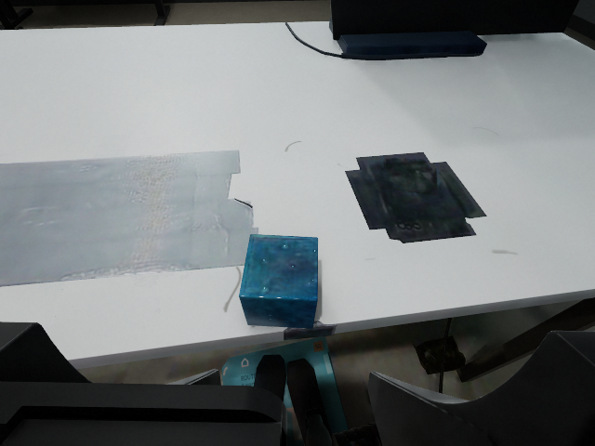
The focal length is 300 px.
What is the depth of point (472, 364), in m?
0.87
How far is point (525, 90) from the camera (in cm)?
54.7
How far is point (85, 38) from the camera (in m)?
0.66
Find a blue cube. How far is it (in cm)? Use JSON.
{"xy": [280, 301], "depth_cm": 22.2}
